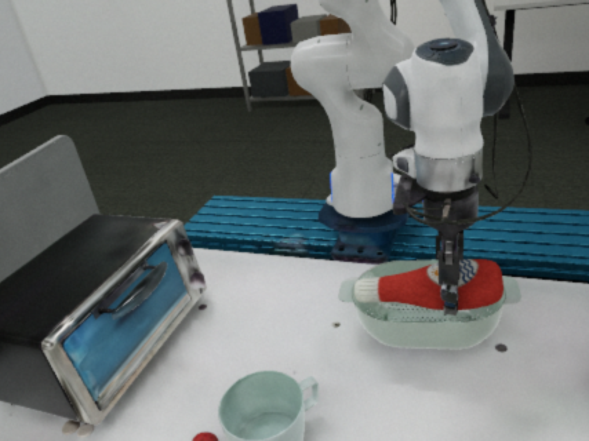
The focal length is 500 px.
Please report the distance between the lens and the toaster oven located at (90, 308). Give it in cm.
Around 80.2 cm.
Compute the norm of the vector from the red sauce bottle located at (385, 290) to the point at (235, 432). Give it in cm.
Around 32.3 cm.
depth from camera for the red sauce bottle located at (385, 290)
Give it in cm.
Around 78.8 cm.
I want the depth gap: how far behind the point at (188, 392) is the point at (215, 247) (cm)?
Around 48.4 cm.
Give me the range from the camera to the point at (120, 409). Give it in cm.
Around 86.4 cm.
I want the one farther from the camera, the point at (288, 223) or the point at (577, 323).
The point at (288, 223).
Is it the point at (486, 233) or the green cup located at (254, 407) that's closer to the camera?
The green cup located at (254, 407).
